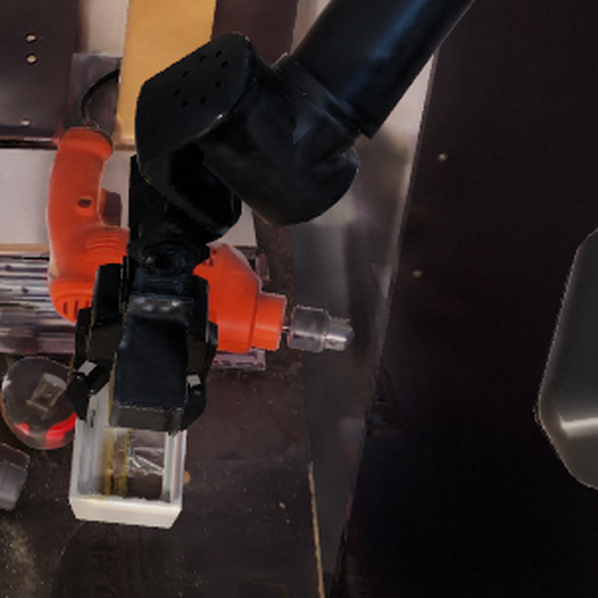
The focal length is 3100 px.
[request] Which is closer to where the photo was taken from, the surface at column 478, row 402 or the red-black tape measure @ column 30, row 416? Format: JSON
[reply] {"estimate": "red-black tape measure @ column 30, row 416"}
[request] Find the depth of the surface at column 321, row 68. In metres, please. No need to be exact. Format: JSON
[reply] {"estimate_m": 2.0}
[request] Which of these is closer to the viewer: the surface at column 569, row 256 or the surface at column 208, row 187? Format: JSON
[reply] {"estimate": "surface at column 208, row 187"}
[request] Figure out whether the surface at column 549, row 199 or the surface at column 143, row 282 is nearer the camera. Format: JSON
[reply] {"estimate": "surface at column 143, row 282"}
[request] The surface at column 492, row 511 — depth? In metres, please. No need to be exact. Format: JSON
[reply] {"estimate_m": 2.8}
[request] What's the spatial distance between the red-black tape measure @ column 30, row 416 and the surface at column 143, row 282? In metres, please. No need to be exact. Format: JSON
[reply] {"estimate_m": 0.3}
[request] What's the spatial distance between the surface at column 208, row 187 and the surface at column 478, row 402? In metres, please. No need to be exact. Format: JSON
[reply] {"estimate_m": 0.7}
